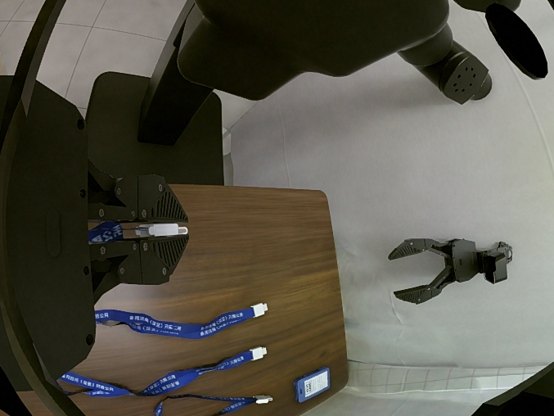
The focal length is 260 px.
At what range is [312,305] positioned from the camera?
63.5 cm

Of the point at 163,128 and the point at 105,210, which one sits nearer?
the point at 105,210

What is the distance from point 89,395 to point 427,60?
29.85 inches

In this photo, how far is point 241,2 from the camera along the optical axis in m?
0.202

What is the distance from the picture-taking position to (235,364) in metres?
0.468

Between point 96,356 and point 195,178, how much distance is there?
2.409 feet

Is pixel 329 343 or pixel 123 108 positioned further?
pixel 123 108

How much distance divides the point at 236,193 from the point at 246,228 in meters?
0.079

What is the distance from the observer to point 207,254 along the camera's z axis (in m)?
0.504

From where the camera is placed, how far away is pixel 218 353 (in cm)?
46.6

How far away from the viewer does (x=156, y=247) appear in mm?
149

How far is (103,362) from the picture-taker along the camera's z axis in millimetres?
332

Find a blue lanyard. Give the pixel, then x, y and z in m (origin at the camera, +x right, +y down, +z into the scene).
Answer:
(207, 328), at (-0.134, 0.234, 0.464)

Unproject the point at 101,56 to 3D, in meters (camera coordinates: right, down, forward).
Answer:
(-0.972, -0.848, 1.070)

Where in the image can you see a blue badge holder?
(308, 391)

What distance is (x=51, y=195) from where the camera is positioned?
0.176 feet

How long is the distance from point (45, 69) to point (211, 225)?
1.355m

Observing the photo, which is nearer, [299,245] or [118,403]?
[118,403]

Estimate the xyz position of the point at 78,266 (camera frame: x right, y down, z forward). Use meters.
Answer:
(-0.060, 0.018, 0.063)
